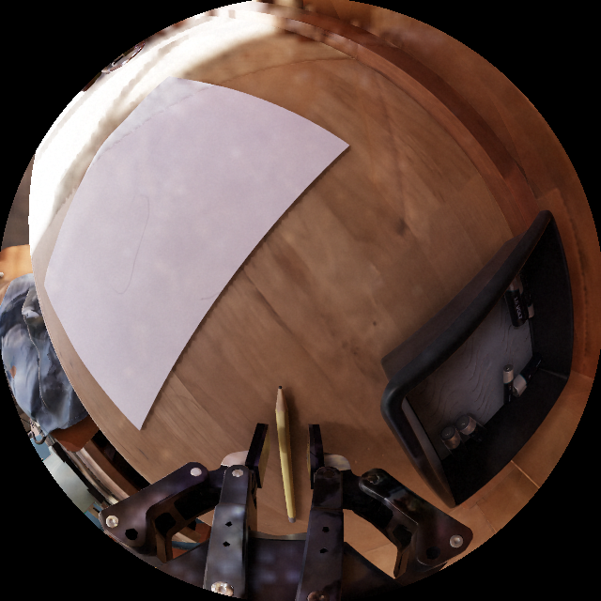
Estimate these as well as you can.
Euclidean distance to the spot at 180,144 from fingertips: 0.211m
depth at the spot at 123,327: 0.115m
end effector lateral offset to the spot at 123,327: left 0.123m
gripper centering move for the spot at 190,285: left 0.058m; up 0.093m
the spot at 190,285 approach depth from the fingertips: 0.006m
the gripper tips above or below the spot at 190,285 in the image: below
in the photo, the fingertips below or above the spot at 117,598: above
